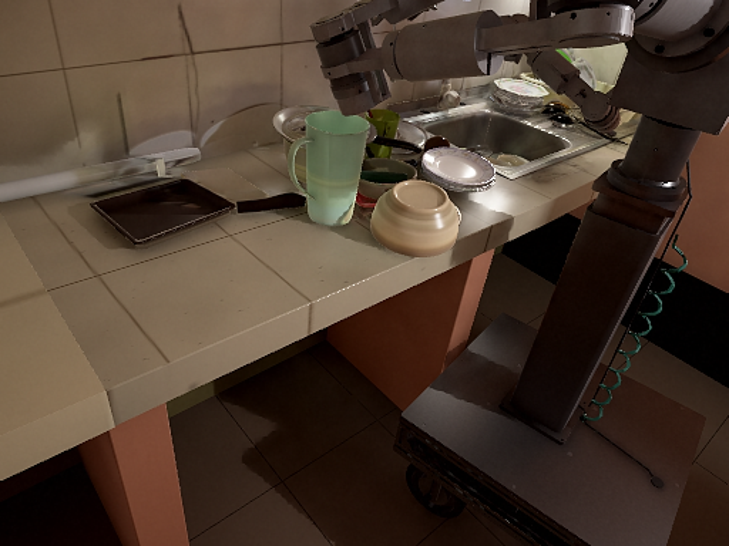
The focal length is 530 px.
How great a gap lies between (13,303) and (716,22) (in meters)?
1.05

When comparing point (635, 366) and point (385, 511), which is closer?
point (385, 511)

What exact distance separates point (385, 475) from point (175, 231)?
1.04 meters

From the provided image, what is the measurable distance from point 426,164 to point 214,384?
104.1 cm

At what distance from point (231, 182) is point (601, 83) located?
1.59 m

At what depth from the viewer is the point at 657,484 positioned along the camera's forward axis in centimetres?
121.5

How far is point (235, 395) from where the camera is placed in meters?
1.83

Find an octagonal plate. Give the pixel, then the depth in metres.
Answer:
(517, 86), 1.960 metres

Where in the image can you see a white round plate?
[457, 171]

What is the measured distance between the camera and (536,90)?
1939mm

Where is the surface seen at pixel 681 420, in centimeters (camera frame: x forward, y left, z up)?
(138.8, -83.1, -38.6)

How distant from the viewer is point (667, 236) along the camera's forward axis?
2.13 meters

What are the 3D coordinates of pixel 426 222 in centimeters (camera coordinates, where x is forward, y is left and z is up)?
(104.1, -12.2, 9.9)

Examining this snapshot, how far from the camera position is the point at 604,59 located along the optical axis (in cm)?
209.6

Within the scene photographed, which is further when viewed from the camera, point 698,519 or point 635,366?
point 635,366

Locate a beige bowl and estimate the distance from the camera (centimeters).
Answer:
(433, 231), 104.5 centimeters

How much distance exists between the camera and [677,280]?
7.062 ft

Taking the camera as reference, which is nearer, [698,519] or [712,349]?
[698,519]

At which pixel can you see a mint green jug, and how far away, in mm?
[329, 184], 1058 mm

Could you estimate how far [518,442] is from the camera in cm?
127.2

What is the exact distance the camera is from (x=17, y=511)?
4.712ft

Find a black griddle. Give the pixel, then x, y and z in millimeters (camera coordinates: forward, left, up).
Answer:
(192, 205), at (1132, 367, 145)
